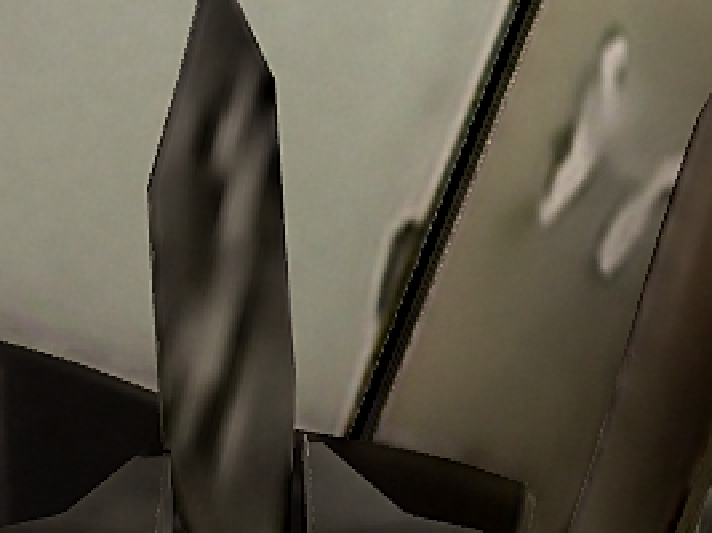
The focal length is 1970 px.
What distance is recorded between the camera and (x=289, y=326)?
0.165 metres

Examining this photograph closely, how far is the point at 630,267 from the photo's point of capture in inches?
12.79

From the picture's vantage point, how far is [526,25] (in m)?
0.329

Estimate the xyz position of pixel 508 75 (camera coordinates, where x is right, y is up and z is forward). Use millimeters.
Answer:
(25, 31, 328)

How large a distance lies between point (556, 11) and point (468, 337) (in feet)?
0.179

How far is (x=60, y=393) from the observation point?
0.310 m

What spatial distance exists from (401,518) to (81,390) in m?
0.175

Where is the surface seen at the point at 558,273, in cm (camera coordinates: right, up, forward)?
(3.3, -0.1, 32.4)

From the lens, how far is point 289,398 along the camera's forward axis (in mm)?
165

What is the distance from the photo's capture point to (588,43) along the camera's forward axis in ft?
1.061

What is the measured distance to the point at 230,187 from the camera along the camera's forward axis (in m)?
0.165

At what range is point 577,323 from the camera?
1.063 feet

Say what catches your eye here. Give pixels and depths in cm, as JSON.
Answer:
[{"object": "pointed grey metallic blade", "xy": [244, 339], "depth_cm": 16.5}]
